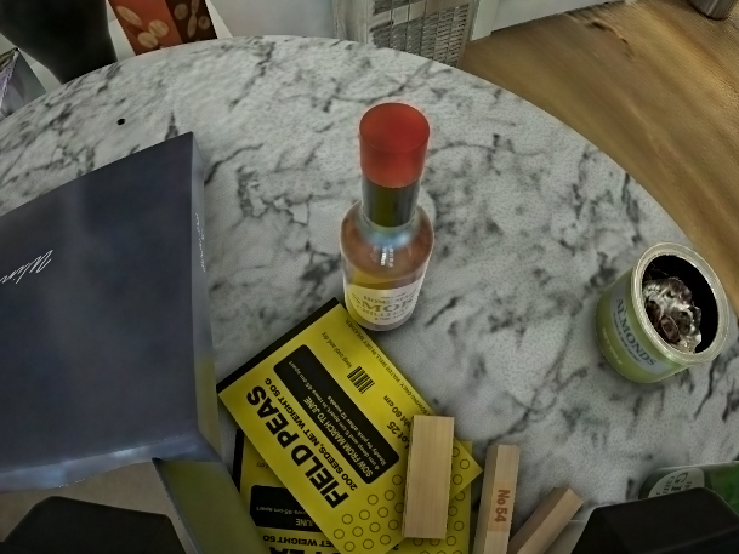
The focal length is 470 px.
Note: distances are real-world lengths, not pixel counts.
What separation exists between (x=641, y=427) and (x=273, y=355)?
0.268m

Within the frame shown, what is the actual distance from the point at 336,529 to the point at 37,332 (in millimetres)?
208

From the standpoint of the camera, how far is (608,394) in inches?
11.71

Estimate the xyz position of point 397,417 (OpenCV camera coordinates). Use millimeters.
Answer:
(18, 89, 286)

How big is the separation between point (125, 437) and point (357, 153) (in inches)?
11.29

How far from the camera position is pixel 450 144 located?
38.0 centimetres

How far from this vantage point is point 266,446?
276 mm

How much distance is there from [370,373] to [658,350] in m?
0.188

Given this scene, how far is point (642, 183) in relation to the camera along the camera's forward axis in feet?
4.238

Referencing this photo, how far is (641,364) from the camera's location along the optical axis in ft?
0.903

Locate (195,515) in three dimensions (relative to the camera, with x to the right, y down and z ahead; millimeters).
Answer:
(-74, 102, 171)

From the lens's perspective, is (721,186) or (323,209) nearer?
(323,209)

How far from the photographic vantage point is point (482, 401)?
296 mm

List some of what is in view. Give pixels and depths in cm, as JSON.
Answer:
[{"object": "yellow flat package", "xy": [328, 380], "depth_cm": 29.4}, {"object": "wooden block", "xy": [435, 496], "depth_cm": 25.2}, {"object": "open green tin can", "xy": [701, 290], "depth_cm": 28.1}, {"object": "brown hot sauce bottle", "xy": [371, 239], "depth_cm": 21.6}]

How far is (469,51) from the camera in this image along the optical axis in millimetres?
1497

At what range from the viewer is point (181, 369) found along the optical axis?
6.93 inches

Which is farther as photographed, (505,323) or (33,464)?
(505,323)

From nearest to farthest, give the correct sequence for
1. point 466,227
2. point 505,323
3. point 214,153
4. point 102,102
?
point 505,323 → point 466,227 → point 214,153 → point 102,102
